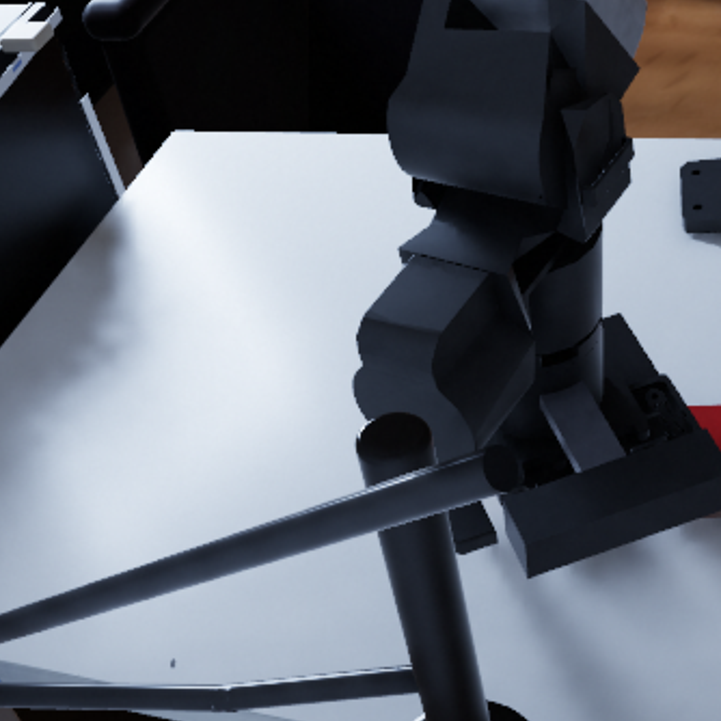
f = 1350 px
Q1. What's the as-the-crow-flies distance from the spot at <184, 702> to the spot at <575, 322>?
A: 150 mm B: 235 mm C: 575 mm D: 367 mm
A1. B

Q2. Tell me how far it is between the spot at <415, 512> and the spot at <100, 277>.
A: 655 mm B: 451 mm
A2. A

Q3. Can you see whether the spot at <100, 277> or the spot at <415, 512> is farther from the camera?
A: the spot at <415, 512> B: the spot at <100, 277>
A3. B

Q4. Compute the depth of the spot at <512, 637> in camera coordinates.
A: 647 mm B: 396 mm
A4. A

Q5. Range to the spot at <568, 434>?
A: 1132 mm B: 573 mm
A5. B

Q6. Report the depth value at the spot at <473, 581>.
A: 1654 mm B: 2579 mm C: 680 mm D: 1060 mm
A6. C

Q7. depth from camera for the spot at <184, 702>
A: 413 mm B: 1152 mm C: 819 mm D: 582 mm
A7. D

